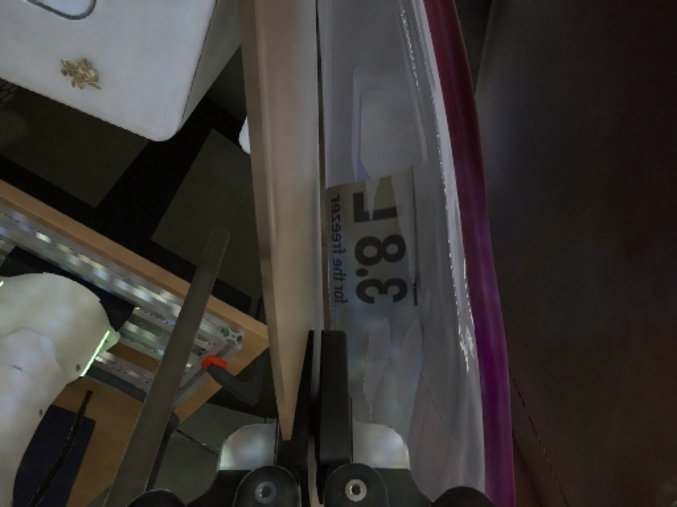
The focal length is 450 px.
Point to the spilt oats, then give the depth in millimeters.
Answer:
(83, 65), 410 millimeters

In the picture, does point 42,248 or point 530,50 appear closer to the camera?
point 530,50

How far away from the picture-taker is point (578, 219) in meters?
0.161

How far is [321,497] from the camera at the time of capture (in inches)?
3.96

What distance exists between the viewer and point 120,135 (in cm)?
141.2

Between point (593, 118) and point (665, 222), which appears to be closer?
point (665, 222)

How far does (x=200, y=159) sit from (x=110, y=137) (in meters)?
0.279

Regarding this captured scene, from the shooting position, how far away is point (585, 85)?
15.4 cm

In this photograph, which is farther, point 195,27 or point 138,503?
point 195,27

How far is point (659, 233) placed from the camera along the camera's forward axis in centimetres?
12.3

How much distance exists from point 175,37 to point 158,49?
2.0cm

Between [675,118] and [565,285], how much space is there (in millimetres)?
74

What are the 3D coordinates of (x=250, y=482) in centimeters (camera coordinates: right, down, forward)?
(-1.7, 4.3, 8.4)

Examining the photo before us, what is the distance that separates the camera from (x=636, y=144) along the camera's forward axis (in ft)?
0.427

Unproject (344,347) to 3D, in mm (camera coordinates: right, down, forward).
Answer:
(2, 24, 114)

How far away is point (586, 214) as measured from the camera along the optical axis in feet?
0.514

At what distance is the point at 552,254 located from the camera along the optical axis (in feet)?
0.594

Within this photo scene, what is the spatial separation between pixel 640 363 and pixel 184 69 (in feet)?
1.377
